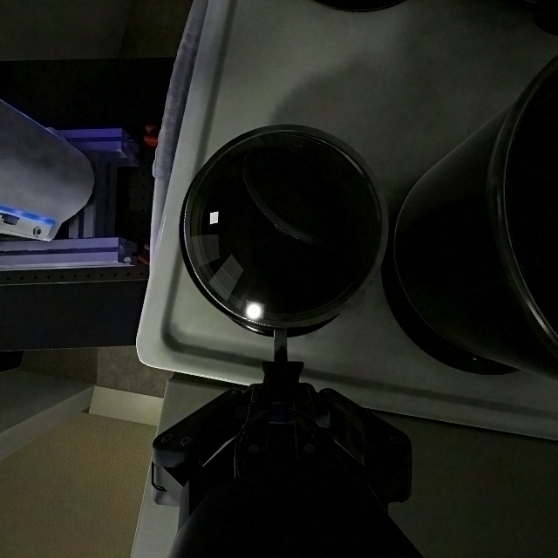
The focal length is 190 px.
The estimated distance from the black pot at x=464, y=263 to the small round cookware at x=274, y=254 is 4.9 in.
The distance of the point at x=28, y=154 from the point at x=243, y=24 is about 12.7 in.
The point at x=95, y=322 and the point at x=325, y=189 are 19.4 in apart.
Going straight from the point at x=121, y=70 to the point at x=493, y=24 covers 26.0 in.
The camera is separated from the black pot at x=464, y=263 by 4.9 in.
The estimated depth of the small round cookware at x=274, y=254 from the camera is 4.9 in.
